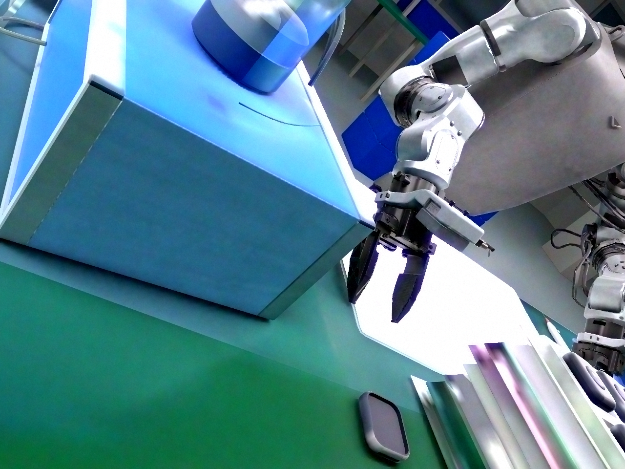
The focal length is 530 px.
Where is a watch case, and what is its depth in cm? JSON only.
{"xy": [378, 435], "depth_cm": 38.6}
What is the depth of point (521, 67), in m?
0.715
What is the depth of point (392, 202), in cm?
52.0
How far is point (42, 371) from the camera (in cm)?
25.5
